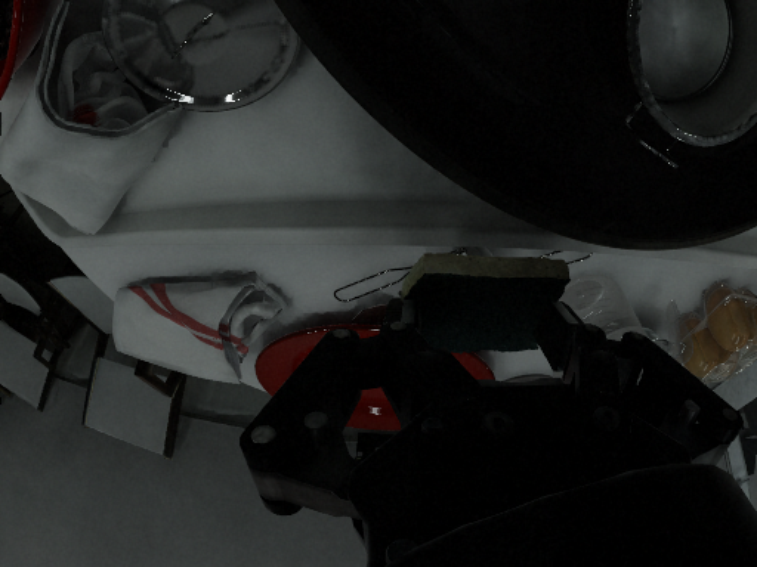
Question: Tell me how much farther the gripper must advance to line up with the white towel at (210, 321). Give it in cm. Tell me briefly.
Answer: Around 5.2 cm forward.

Question: how far up or down should you move the gripper, in its own frame, to line up on the white towel at (210, 321), in cm? Tell me briefly.
Answer: 4.6 cm down relative to the gripper axis.

Question: left or right of the gripper, the white towel at (210, 321)? Tell me briefly.
Answer: Hmm, left.

